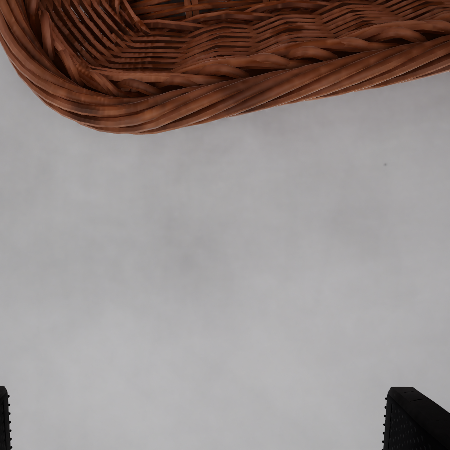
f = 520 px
<question>am I lined up on the surface at (426, 78) to within 5 centimeters</question>
<answer>no</answer>
<question>am I lined up on the orange brown wicker basket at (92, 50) to within 5 centimeters</question>
<answer>no</answer>
<question>Approach-axis distance from fingertips to the orange brown wicker basket, please.</question>
<answer>7.1 centimeters</answer>
